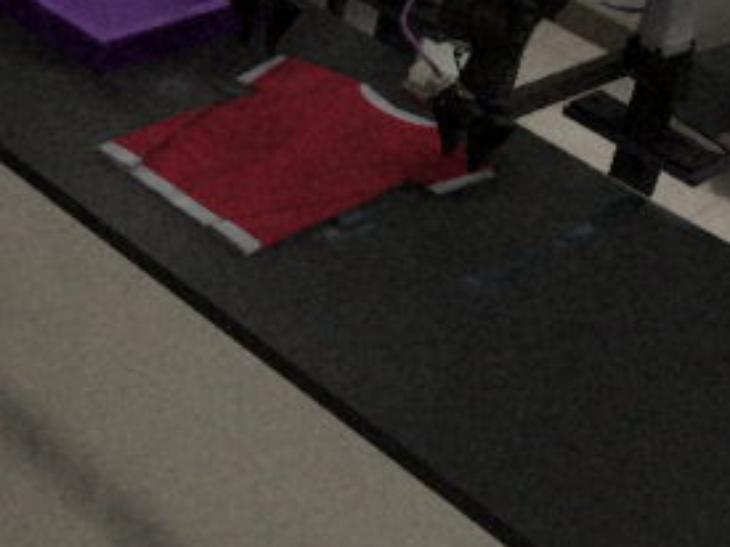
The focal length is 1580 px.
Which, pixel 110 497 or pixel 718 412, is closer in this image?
pixel 718 412

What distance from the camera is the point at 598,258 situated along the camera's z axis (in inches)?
77.21

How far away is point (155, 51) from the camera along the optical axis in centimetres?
216.7

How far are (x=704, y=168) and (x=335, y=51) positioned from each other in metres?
0.55

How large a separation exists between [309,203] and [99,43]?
0.38m

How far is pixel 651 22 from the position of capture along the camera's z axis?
209.6 centimetres

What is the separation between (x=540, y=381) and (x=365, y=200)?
1.193ft

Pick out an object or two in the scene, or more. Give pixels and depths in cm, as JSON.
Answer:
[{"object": "red garment", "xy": [258, 165], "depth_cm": 197.8}]

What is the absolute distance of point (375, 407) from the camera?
1629 mm

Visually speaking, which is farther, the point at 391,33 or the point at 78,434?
the point at 391,33

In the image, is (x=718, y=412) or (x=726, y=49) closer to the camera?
(x=718, y=412)

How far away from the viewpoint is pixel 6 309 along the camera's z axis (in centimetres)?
201.6

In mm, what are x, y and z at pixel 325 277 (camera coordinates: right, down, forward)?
(-46, 4, 1809)

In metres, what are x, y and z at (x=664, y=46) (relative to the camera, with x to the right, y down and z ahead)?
(0.392, -0.298, 2.095)

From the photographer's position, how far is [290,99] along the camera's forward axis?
2140 mm

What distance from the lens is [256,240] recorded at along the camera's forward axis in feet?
6.00

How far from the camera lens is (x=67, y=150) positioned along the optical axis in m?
1.93

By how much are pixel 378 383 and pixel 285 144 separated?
0.48 metres
